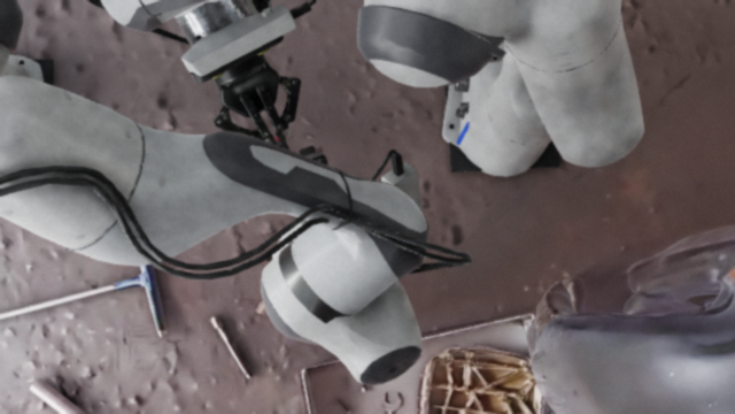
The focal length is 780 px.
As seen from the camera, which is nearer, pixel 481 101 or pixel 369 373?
pixel 369 373

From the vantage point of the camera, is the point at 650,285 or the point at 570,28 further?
the point at 650,285

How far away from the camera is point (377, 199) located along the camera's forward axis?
0.716 m

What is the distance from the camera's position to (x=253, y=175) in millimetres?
618

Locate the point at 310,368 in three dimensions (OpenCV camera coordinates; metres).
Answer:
(-0.080, 0.226, 1.095)

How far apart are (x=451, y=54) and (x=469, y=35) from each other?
20 mm

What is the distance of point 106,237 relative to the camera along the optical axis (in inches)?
22.60

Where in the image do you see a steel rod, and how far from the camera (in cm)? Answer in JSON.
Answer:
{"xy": [238, 359], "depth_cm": 113.4}

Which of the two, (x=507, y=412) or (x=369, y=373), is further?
(x=507, y=412)

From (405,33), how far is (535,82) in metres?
0.255

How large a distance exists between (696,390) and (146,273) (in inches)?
29.93

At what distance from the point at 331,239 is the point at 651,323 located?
0.311m

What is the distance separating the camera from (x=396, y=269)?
73.1cm

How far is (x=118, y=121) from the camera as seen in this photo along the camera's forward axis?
0.578 metres

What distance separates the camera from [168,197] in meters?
0.587

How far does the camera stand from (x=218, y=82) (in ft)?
3.324

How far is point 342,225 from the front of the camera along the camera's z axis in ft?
2.245

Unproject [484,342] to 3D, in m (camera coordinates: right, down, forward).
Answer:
(0.174, 0.202, 1.170)
